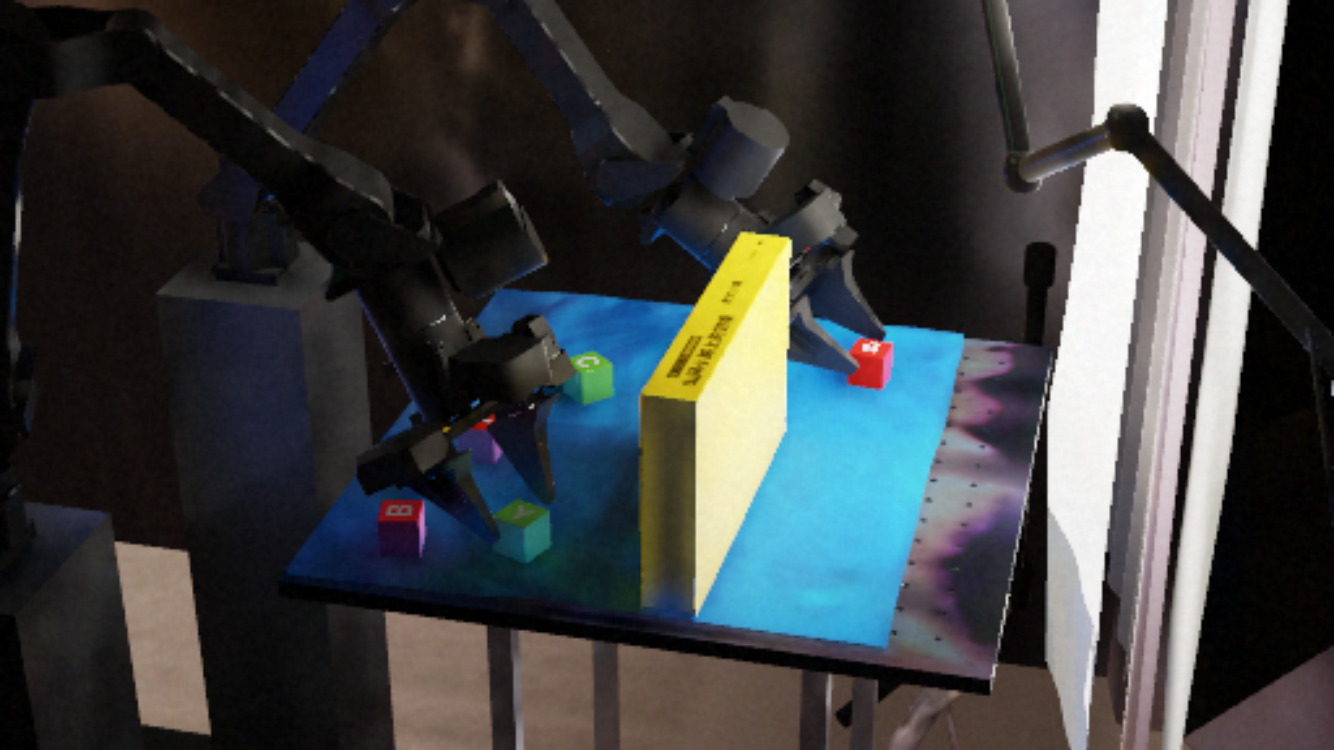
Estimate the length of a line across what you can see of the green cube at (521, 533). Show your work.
True size ≈ 4.5 cm
Edge pixels: (521, 500), (521, 561)
Size in the image = 561 − 500 = 61 px
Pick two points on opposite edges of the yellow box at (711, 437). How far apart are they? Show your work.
True size ≈ 23.2 cm
Edge pixels: (707, 593), (716, 274)
Size in the image = √((716 − 707)² + (593 − 274)²) = 319 px
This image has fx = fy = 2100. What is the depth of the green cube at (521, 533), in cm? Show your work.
Depth = focal length × true size ÷ size in the image = 2100 × 4.5 ÷ 61 = 154.9 cm
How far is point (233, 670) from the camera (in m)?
2.080
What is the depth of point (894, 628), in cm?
141.8
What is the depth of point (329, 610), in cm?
202.3
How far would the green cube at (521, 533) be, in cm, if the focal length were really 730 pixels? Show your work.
Depth = focal length × true size ÷ size in the image = 730 × 4.5 ÷ 61 = 53.9 cm
